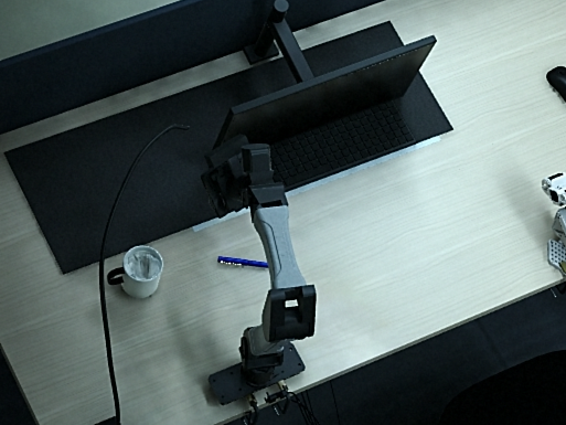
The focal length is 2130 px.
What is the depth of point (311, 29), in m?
4.919
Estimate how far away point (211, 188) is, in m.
4.299
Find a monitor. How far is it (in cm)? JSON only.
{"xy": [362, 81], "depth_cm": 460.5}
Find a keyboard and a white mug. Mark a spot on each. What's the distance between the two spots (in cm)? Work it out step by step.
Keyboard: pixel (376, 121), depth: about 480.7 cm
White mug: pixel (148, 288), depth: about 445.6 cm
Offset in the image plane: about 58.9 cm
Depth offset = 480.7 - 445.6 = 35.1 cm
Distance = sqrt(offset in the image plane^2 + depth offset^2) = sqrt(58.9^2 + 35.1^2) = 68.6 cm
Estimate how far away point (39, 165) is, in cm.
459.6
